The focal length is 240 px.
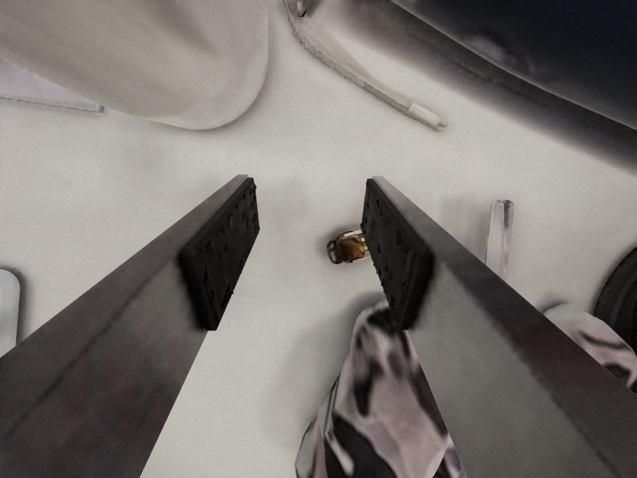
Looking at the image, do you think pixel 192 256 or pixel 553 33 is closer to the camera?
pixel 192 256

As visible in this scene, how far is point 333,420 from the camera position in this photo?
111 millimetres

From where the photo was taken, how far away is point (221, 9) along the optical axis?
71 millimetres

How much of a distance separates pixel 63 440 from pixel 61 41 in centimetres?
8.2

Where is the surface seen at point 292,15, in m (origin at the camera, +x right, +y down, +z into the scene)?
(-0.014, -0.124, 0.131)

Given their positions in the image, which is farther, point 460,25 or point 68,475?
point 460,25

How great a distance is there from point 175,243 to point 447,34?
15.2cm

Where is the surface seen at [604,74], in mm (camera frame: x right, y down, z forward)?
(113, -65, 93)

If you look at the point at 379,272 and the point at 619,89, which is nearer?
the point at 379,272

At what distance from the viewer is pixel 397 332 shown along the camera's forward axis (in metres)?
0.124

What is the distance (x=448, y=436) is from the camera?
93 millimetres

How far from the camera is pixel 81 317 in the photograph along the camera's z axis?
0.094ft

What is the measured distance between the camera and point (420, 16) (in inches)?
4.41

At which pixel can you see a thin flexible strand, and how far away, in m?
(422,116), 0.134 m

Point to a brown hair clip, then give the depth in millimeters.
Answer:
(342,246), 135 millimeters

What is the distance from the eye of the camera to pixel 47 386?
0.022 m

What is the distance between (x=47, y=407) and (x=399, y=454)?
113 millimetres

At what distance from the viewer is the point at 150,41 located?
0.063 metres
